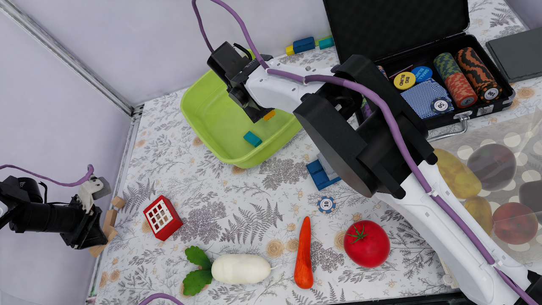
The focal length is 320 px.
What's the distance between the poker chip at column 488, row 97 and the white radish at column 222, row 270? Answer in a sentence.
A string stretched from the poker chip at column 488, row 97 to the white radish at column 222, row 270 would measure 0.651 meters.
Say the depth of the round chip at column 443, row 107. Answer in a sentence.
The camera sees the round chip at column 443, row 107 at a depth of 0.673 meters.
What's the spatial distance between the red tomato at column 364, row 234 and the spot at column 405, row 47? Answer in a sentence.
From the red tomato at column 364, row 234 to the spot at column 405, row 47 it is 0.491 meters.
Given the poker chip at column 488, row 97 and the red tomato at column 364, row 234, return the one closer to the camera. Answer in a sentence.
Weighing the poker chip at column 488, row 97 against the red tomato at column 364, row 234 for camera distance, the nearer is the red tomato.
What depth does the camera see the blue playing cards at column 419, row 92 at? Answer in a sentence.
The distance between the lens and the blue playing cards at column 419, row 92 is 0.715 meters.
